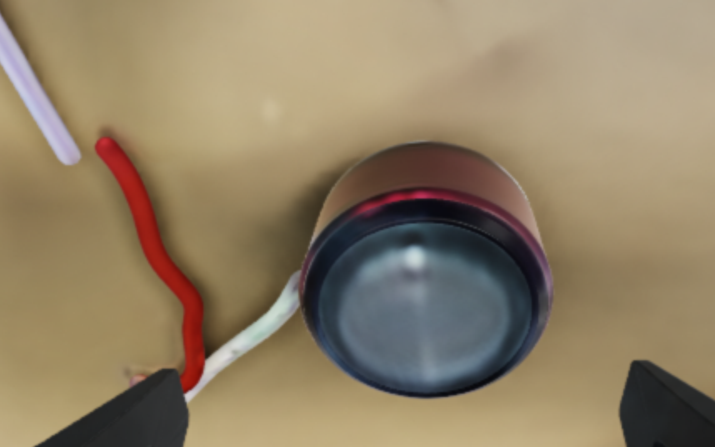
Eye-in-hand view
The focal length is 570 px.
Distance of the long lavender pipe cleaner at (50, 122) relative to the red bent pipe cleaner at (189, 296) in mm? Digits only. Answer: 67
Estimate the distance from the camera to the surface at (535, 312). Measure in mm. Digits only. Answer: 146
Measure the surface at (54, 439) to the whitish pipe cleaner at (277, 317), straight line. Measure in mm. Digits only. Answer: 110
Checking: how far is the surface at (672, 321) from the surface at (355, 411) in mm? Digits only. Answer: 121
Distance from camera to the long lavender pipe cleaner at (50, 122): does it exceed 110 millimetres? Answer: Yes.
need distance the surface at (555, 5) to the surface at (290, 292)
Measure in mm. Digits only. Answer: 113
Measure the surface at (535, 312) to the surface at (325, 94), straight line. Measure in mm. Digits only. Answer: 85
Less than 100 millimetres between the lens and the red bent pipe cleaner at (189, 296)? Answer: No.
